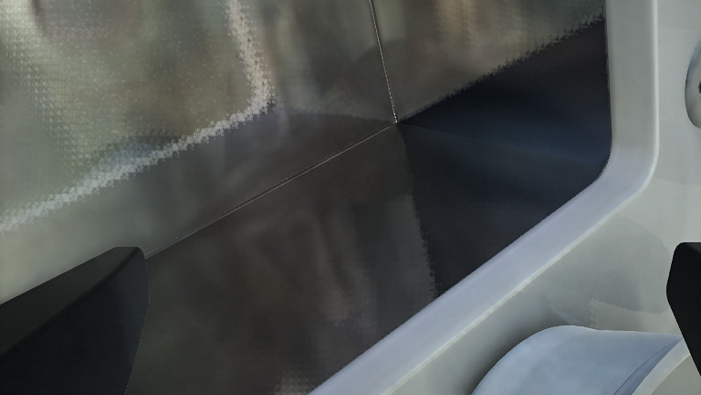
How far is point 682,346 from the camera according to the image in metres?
0.187

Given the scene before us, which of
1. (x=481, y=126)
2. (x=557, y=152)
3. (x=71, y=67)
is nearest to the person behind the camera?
(x=71, y=67)

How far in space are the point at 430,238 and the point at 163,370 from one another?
11.6 centimetres

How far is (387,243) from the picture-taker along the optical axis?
284 millimetres

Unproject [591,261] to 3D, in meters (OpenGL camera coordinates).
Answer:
(0.094, -0.025, -0.261)

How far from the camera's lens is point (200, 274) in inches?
11.78

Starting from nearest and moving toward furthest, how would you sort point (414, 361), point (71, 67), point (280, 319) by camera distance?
point (414, 361)
point (280, 319)
point (71, 67)

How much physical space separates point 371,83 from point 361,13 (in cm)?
4.0

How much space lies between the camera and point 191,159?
331mm

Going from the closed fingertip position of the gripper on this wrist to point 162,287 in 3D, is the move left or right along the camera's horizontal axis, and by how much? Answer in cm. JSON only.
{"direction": "left", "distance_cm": 9.3}

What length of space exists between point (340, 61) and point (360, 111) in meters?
0.032

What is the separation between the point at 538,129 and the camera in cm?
31.9

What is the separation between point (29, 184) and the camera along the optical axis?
289 millimetres

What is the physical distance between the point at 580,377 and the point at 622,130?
0.396 feet

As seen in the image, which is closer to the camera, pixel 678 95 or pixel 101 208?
pixel 678 95

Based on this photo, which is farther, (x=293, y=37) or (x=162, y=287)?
(x=293, y=37)

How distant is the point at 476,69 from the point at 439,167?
52 millimetres

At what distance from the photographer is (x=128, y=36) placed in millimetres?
301

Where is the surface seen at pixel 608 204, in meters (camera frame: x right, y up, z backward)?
(0.103, -0.003, -0.268)

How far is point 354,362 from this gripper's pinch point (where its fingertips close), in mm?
118

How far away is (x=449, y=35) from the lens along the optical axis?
0.337 meters

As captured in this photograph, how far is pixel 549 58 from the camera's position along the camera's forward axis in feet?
0.969

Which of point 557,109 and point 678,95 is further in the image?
point 557,109

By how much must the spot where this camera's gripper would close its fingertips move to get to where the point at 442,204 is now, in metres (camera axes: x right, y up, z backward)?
(0.032, 0.010, -0.193)

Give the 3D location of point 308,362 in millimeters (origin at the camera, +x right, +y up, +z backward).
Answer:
(-14, -56, -228)

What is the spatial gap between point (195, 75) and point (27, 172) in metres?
0.087

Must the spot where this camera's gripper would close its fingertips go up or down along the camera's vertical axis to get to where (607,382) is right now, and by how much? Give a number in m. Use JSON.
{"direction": "down", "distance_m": 0.041}
